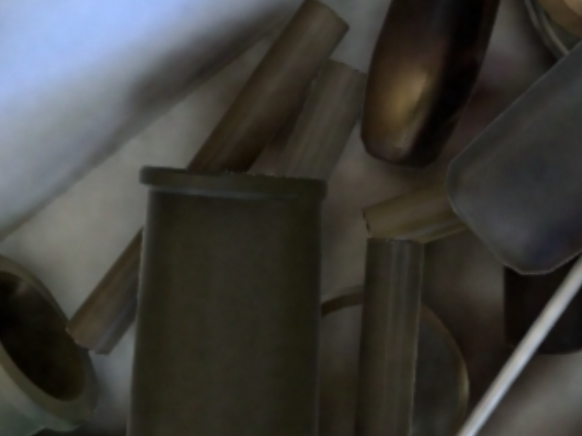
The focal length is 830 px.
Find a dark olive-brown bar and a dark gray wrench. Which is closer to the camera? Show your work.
Dark olive-brown bar: pixel (381, 278), depth ~ 20.8 cm
Dark gray wrench: pixel (565, 198), depth ~ 18.8 cm
Comparison: 18.8 < 20.8
Closer to the camera: dark gray wrench
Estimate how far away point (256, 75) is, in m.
0.227
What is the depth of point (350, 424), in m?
0.224
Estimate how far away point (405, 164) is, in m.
0.219
